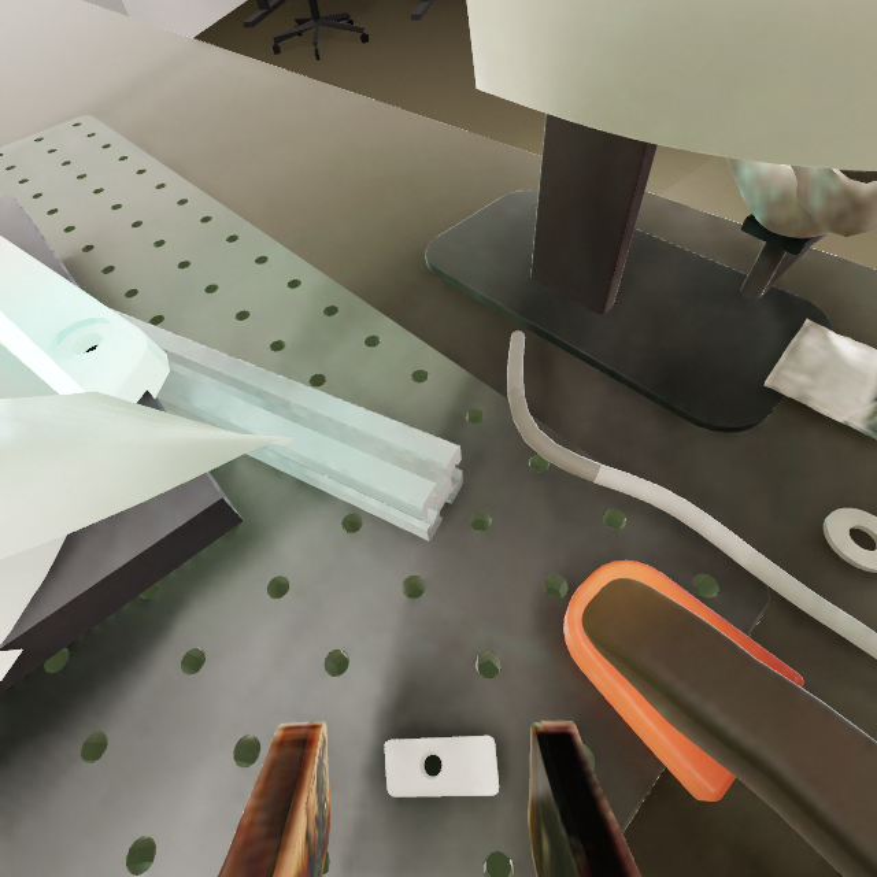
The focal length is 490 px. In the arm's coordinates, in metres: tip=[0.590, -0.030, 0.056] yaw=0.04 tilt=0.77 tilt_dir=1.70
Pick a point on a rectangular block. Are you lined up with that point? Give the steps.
Rectangular block: at (472, 757)
Where the gripper would land if it went straight down: (441, 773)
Gap right in the picture ≈ 0.006 m
Gap up in the picture ≈ 0.002 m
Picture right, in the arm's axes = (cos(yaw), sin(yaw)) = (cos(0.04), sin(0.04)) = (0.999, 0.040)
Picture up, in the arm's axes = (-sin(yaw), cos(yaw)) = (-0.040, 0.999)
Move = gap right * picture right + gap up * picture up = 0.006 * (0.999, 0.040) + 0.002 * (-0.040, 0.999) = (0.006, 0.002) m
Goal = tip + move = (0.590, -0.030) + (0.006, 0.002) = (0.596, -0.028) m
Distance to move = sqrt(0.006^2 + 0.002^2) = 0.006 m
Lined up (within 0.02 m)? 0.006 < 0.02, so yes
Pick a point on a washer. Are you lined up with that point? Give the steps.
Washer: at (850, 518)
Where the gripper would land if it went straight down: (441, 773)
Gap right in the picture ≈ 0.113 m
Gap up in the picture ≈ 0.059 m
Picture right, in the arm's axes = (cos(yaw), sin(yaw)) = (cos(0.04), sin(0.04)) = (0.999, 0.040)
Picture up, in the arm's axes = (-sin(yaw), cos(yaw)) = (-0.040, 0.999)
Move = gap right * picture right + gap up * picture up = 0.113 * (0.999, 0.040) + 0.059 * (-0.040, 0.999) = (0.111, 0.063) m
Goal = tip + move = (0.590, -0.030) + (0.111, 0.063) = (0.701, 0.033) m
Distance to move = sqrt(0.111^2 + 0.063^2) = 0.128 m
Lined up (within 0.02 m)? 0.128 >= 0.02, so no
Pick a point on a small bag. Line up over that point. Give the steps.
Small bag: at (799, 374)
Where the gripper would land if it went straight down: (441, 773)
Gap right in the picture ≈ 0.121 m
Gap up in the picture ≈ 0.111 m
Picture right, in the arm's axes = (cos(yaw), sin(yaw)) = (cos(0.04), sin(0.04)) = (0.999, 0.040)
Picture up, in the arm's axes = (-sin(yaw), cos(yaw)) = (-0.040, 0.999)
Move = gap right * picture right + gap up * picture up = 0.121 * (0.999, 0.040) + 0.111 * (-0.040, 0.999) = (0.116, 0.116) m
Goal = tip + move = (0.590, -0.030) + (0.116, 0.116) = (0.706, 0.086) m
Distance to move = sqrt(0.116^2 + 0.116^2) = 0.164 m
Lined up to begin with (within 0.02 m)? 0.164 >= 0.02, so no
